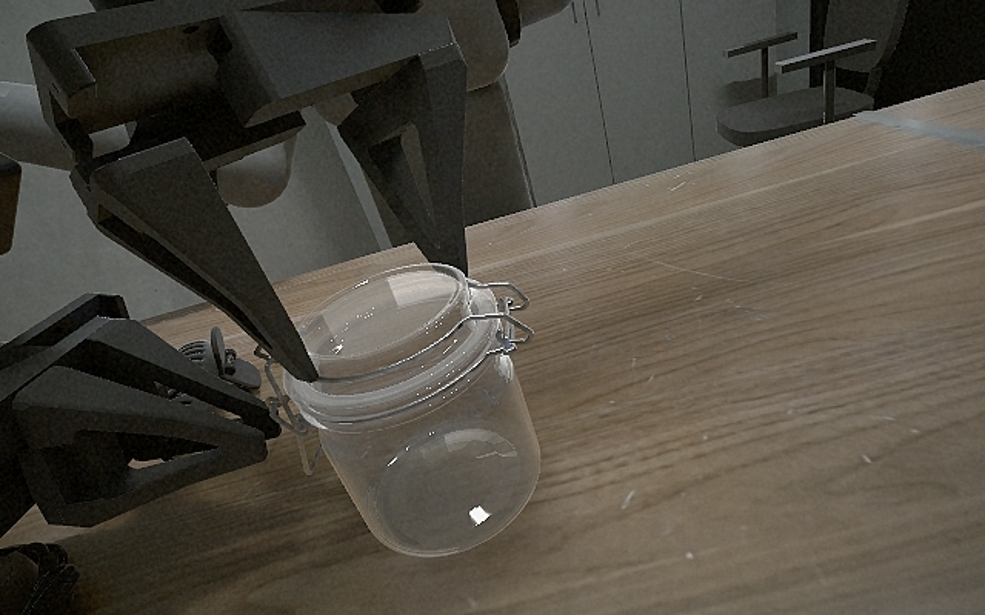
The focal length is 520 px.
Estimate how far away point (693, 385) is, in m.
0.24
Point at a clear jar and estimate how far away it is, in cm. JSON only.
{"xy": [393, 412], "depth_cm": 15.8}
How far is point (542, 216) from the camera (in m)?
0.48
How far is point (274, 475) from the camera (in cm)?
26.2
